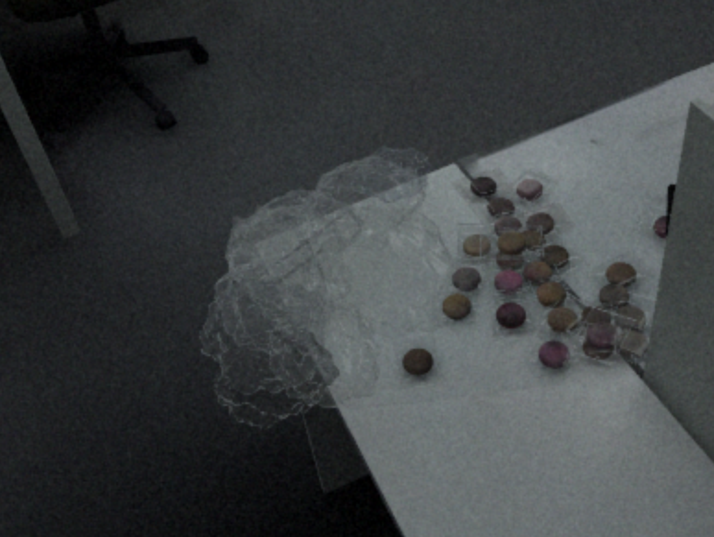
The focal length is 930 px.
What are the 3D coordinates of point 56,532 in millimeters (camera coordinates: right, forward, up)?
(-662, 2015, -581)

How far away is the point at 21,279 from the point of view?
257.6 centimetres

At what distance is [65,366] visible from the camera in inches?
92.11

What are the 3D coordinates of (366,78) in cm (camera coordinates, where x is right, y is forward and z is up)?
(2.9, 303.9, 61.9)

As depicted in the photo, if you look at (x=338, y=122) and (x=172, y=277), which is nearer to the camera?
(x=172, y=277)

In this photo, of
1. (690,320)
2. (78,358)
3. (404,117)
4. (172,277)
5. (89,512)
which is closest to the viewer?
(690,320)

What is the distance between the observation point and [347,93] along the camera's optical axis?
2996mm

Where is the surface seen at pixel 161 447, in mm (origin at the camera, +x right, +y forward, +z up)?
(-455, 2138, -416)

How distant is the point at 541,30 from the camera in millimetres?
3109

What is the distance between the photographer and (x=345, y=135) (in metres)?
2.849

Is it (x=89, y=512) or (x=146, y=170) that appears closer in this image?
(x=89, y=512)

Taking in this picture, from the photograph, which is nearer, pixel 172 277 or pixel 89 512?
pixel 89 512

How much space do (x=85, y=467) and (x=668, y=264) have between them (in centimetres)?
152.0

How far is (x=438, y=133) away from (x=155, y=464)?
1306mm

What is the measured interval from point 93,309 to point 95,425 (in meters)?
0.384

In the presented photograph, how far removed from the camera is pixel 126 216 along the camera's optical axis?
2.707 meters

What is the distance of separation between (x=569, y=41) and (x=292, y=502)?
182.2cm

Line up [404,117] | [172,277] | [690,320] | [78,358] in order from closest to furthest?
[690,320]
[78,358]
[172,277]
[404,117]

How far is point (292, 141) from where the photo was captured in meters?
2.860

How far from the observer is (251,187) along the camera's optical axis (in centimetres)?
273.4

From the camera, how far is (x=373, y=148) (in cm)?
279.1

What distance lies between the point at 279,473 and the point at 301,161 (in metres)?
1.067

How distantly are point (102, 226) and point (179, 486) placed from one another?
0.944m
